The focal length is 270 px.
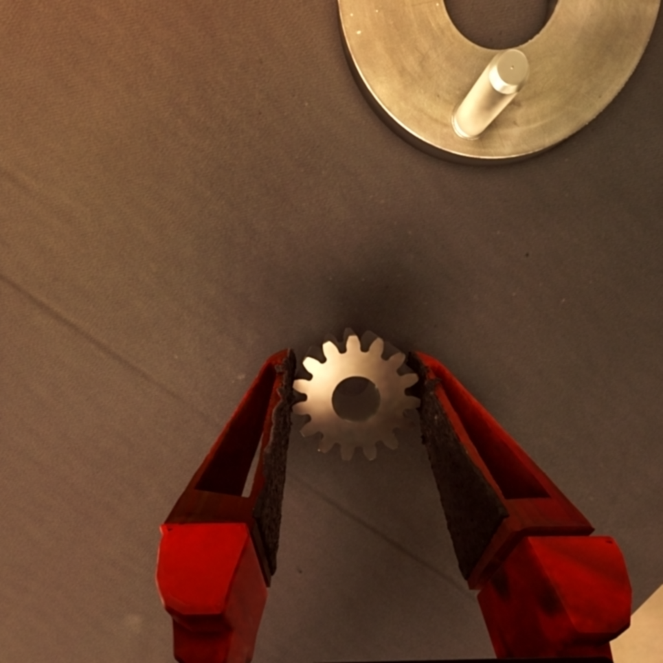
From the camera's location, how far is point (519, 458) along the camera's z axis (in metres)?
0.056

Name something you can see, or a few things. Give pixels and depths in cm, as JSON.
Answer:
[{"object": "gear", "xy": [321, 368], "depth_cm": 8.4}, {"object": "silver carrier", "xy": [452, 73], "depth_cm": 11.4}]

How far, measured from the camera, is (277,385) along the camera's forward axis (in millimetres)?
78

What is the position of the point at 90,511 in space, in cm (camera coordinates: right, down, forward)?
(-12.9, 9.7, 14.3)

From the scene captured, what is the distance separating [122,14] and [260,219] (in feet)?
0.337

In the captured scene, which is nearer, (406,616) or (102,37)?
(102,37)

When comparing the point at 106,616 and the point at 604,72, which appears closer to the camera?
the point at 604,72

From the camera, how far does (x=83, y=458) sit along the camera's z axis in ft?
0.456

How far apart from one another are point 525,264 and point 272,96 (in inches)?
5.67

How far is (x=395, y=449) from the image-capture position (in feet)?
0.466

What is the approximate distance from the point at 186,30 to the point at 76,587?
0.943 feet

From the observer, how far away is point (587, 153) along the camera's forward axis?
12.7 cm

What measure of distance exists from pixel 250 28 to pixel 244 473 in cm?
17.9

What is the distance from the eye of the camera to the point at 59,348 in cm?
13.2

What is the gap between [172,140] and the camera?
122mm

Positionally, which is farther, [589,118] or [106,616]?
[106,616]

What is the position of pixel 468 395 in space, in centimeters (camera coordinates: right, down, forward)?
(4.0, 1.9, 7.7)

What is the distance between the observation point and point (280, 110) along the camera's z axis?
12.2 cm
